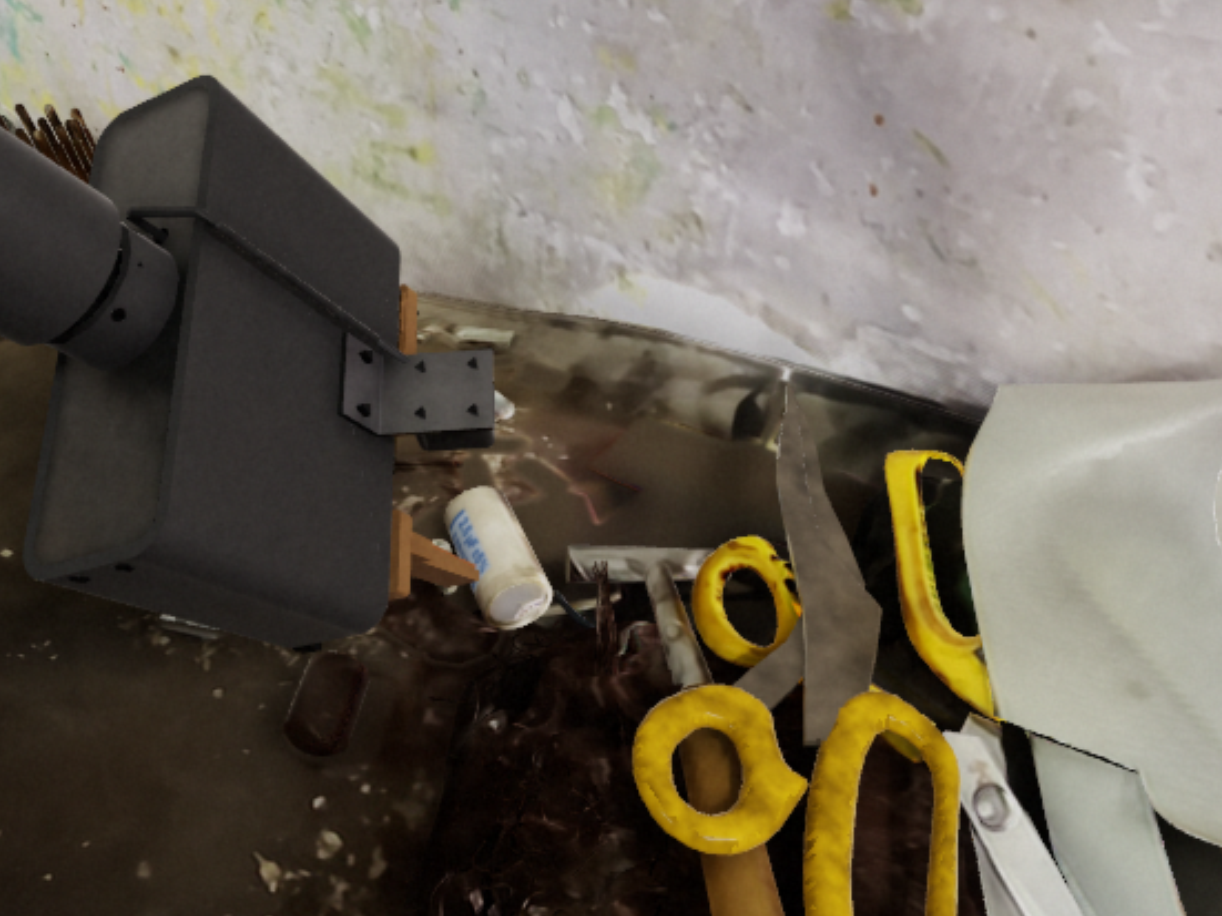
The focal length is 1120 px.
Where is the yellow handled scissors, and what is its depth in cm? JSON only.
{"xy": [1001, 835], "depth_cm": 34.9}
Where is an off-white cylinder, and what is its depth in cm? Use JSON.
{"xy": [502, 542], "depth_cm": 45.7}
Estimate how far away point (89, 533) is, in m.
0.266
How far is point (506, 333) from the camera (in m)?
0.599
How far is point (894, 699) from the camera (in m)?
0.367
